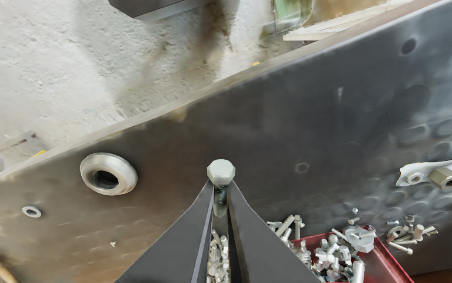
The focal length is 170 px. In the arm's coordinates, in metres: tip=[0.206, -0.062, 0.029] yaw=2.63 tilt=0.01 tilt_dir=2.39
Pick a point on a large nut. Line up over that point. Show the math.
Large nut: pixel (445, 174)
Where the gripper would land: (220, 145)
Error right in the picture ≈ 0.212 m
Error up in the picture ≈ -0.018 m
Picture right, in the arm's axes = (cos(yaw), sin(yaw)) = (cos(2.63), sin(2.63)) = (-0.872, 0.490)
Picture up, in the arm's axes = (-sin(yaw), cos(yaw)) = (-0.490, -0.872)
Move = error right × picture right + error up × picture up = 0.212 × (-0.872, 0.490) + (-0.018) × (-0.490, -0.872) = (-0.176, 0.120) m
Goal = tip + move = (0.206, -0.062) + (-0.176, 0.120) = (0.030, 0.058) m
Distance to move = √((-0.176)² + 0.120²) = 0.213 m
Lined up already (within 0.02 m)? 0.213 ≥ 0.02, so no
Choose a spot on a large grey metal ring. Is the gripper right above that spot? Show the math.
Large grey metal ring: pixel (111, 165)
Where the gripper would land: (220, 145)
Error right in the picture ≈ -0.095 m
Error up in the picture ≈ -0.017 m
Picture right, in the arm's axes = (cos(yaw), sin(yaw)) = (cos(2.63), sin(2.63)) = (-0.872, 0.490)
Picture up, in the arm's axes = (-sin(yaw), cos(yaw)) = (-0.490, -0.872)
Move = error right × picture right + error up × picture up = -0.095 × (-0.872, 0.490) + (-0.017) × (-0.490, -0.872) = (0.091, -0.032) m
Goal = tip + move = (0.206, -0.062) + (0.091, -0.032) = (0.297, -0.094) m
Distance to move = √(0.091² + (-0.032)²) = 0.096 m
Lined up (within 0.02 m)? 0.096 ≥ 0.02, so no
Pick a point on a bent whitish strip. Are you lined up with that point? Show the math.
Bent whitish strip: pixel (426, 165)
Where the gripper would land: (220, 145)
Error right in the picture ≈ 0.203 m
Error up in the picture ≈ -0.017 m
Picture right, in the arm's axes = (cos(yaw), sin(yaw)) = (cos(2.63), sin(2.63)) = (-0.872, 0.490)
Picture up, in the arm's axes = (-sin(yaw), cos(yaw)) = (-0.490, -0.872)
Move = error right × picture right + error up × picture up = 0.203 × (-0.872, 0.490) + (-0.017) × (-0.490, -0.872) = (-0.169, 0.114) m
Goal = tip + move = (0.206, -0.062) + (-0.169, 0.114) = (0.037, 0.052) m
Distance to move = √((-0.169)² + 0.114²) = 0.204 m
Lined up (within 0.02 m)? 0.204 ≥ 0.02, so no
